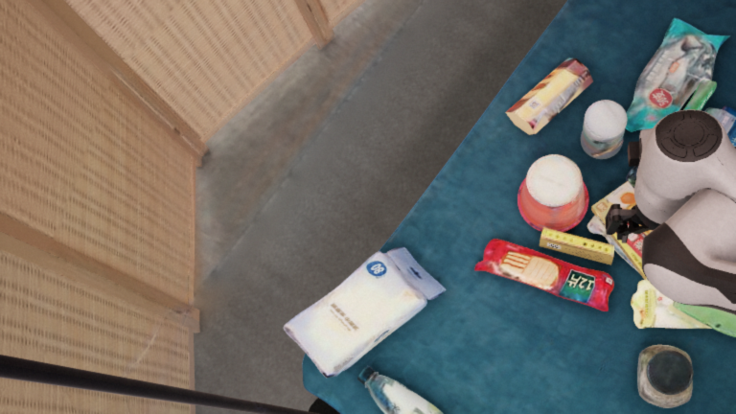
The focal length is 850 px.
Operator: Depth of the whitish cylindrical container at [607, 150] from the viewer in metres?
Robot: Around 1.45m.
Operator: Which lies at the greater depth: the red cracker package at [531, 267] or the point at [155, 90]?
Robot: The point at [155, 90].
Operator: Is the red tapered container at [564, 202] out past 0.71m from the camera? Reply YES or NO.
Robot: YES.
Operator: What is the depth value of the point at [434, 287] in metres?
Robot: Around 1.44m.
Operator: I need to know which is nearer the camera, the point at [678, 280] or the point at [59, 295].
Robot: The point at [678, 280].
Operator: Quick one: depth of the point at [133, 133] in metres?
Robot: Around 2.04m.
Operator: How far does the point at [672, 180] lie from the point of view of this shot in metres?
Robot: Around 0.96m.
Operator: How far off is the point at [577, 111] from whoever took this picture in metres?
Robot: Around 1.52m.
